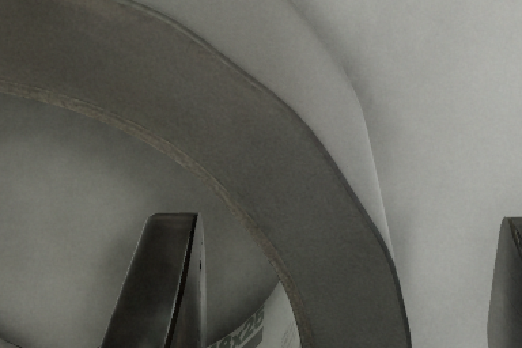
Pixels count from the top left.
lateral gap from the jaws to the spot at (446, 337) = Right by 2.4cm
jaw tips to the spot at (446, 337) forward along the approach axis = 3.2cm
the spot at (480, 347) from gripper fingertips = 6.0cm
the spot at (446, 337) up/down offset (gripper frame) = Down by 3.8cm
